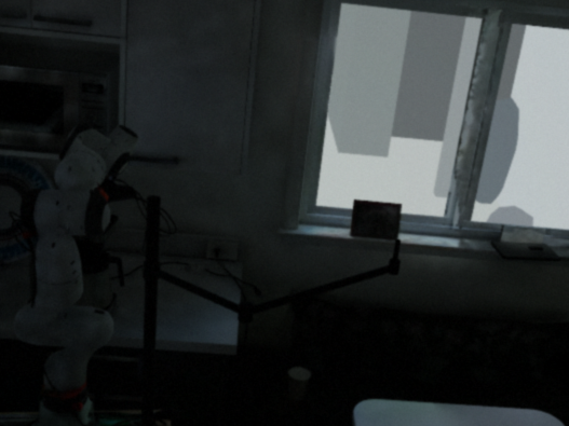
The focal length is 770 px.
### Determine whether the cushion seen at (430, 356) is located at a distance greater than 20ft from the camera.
no

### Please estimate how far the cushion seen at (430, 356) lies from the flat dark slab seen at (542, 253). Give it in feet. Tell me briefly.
It comes to 2.0ft.

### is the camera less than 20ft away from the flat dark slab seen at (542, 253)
yes

